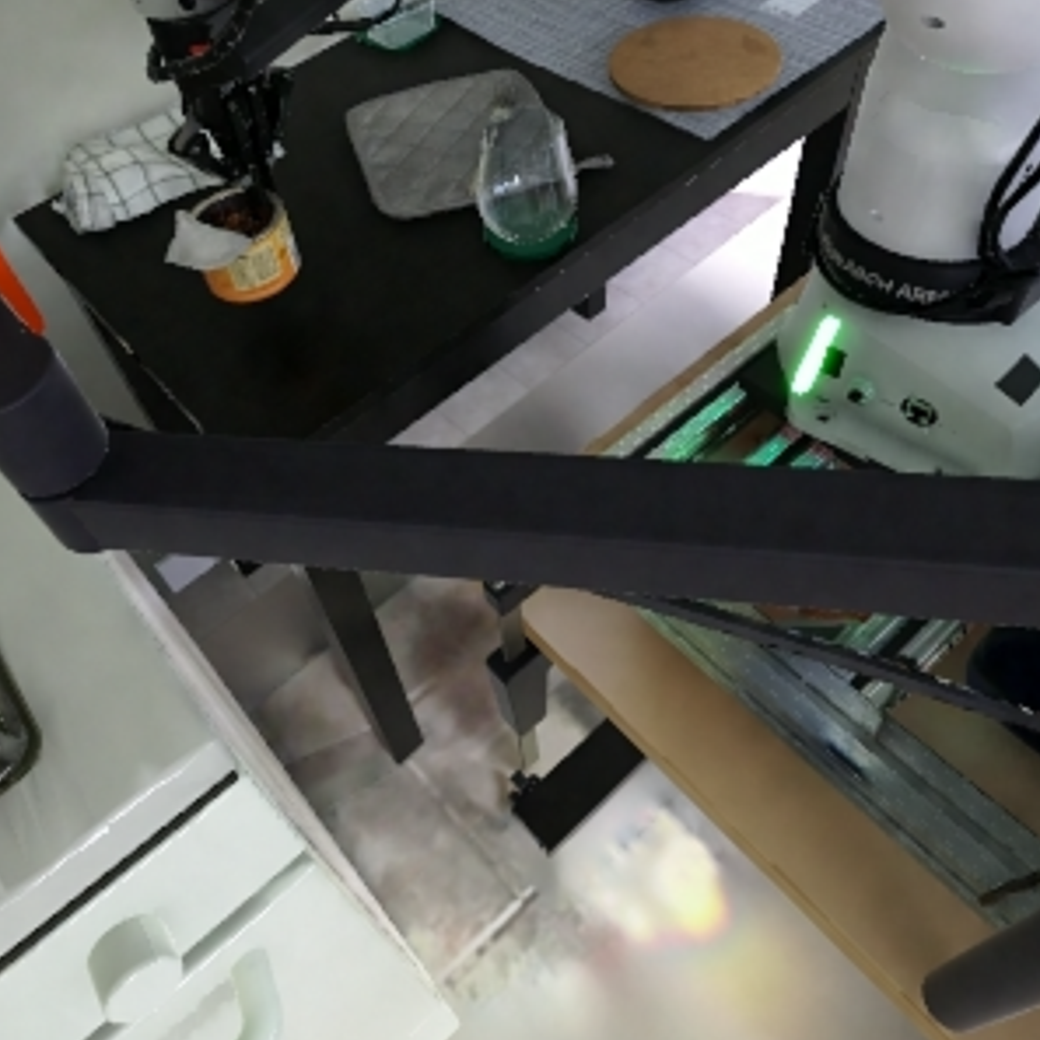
The glass cup @ [537, 197] from the round wooden board @ [674, 54], distance?
A. 20.3 cm
B. 34.7 cm
Answer: B
Is it the orange open can or the round wooden board that's farther from the camera?
A. the round wooden board
B. the orange open can
Answer: A
In the real world, how long is the glass cup?
A. 11.9 cm
B. 40.3 cm
C. 6.5 cm
D. 21.9 cm
Answer: A
How broad is the glass cup?
A. 8.3 cm
B. 14.2 cm
Answer: A
From where this photo was taken, how far away is the grey pot holder?
A. 174.9 cm
B. 94.8 cm
Answer: B
